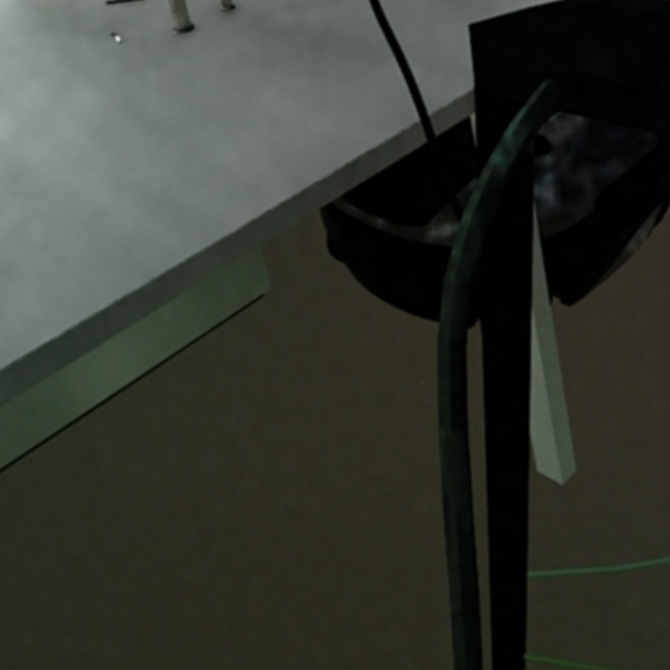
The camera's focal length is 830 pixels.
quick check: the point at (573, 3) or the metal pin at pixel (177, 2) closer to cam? The point at (573, 3).
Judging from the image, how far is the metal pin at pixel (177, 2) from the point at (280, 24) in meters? Approx. 0.126 m.
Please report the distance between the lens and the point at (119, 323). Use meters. Approx. 0.594 m.
